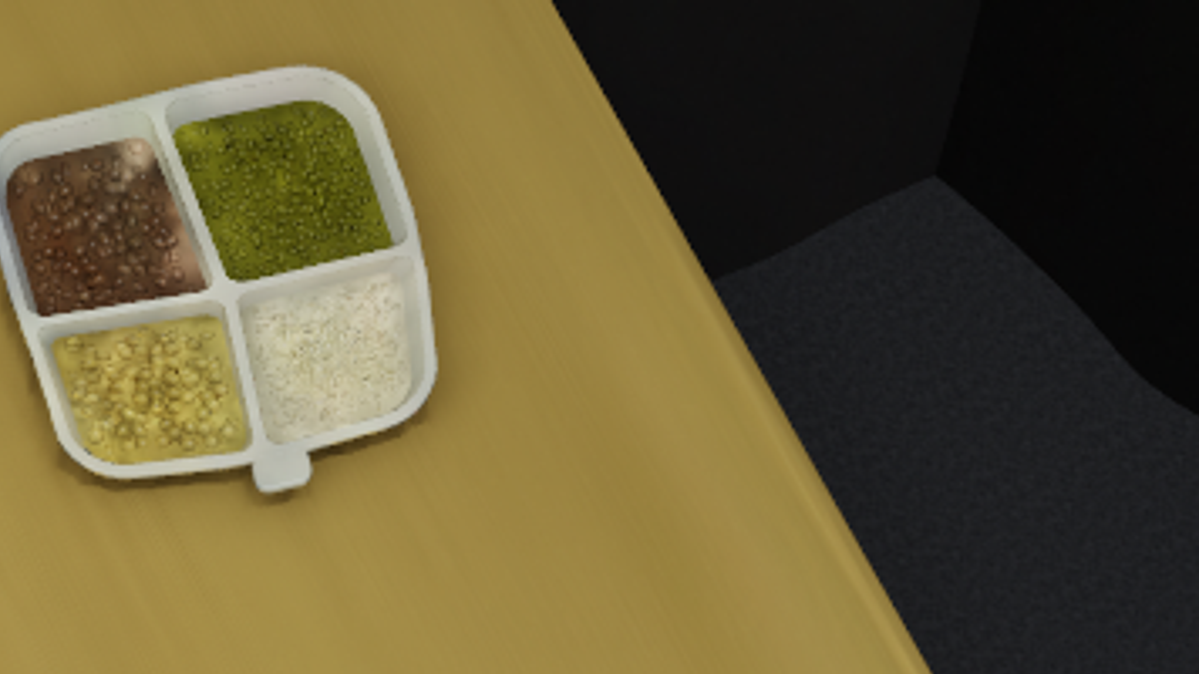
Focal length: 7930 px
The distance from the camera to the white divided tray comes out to 3.14m.
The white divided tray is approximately 0.16m in width.
